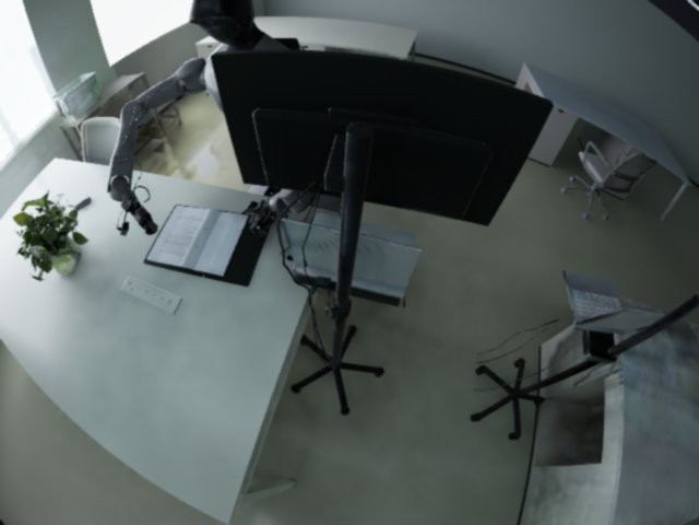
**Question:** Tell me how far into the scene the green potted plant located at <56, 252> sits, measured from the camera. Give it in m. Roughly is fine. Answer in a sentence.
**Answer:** It's roughly 0.87 metres from the lens.

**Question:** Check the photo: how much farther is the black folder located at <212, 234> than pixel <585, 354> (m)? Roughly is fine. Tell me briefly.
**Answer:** Something like 0.32 metres.

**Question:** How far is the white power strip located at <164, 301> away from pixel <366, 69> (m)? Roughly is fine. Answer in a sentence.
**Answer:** The distance is about 1.01 metres.

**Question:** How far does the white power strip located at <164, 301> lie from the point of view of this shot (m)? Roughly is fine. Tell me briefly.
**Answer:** Somewhere near 1.01 metres.

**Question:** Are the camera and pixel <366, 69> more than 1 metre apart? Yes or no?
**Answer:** No.

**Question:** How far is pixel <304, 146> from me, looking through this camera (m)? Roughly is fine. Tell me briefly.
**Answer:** Roughly 0.60 metres.

